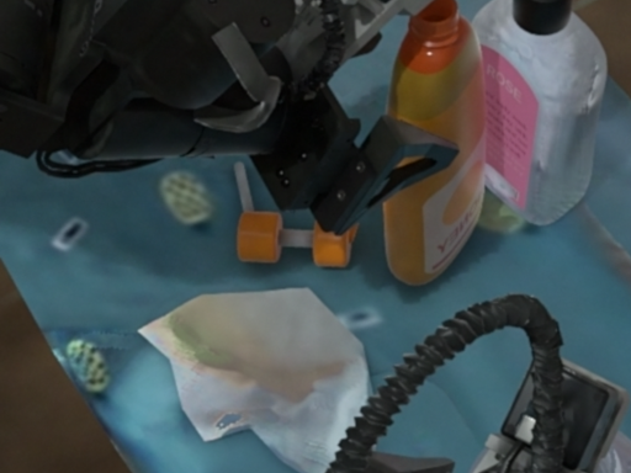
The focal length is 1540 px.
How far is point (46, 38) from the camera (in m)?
0.69
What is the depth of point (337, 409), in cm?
88.4
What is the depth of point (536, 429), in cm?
47.0
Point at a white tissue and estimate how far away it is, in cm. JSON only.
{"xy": [292, 336], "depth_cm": 91.4}
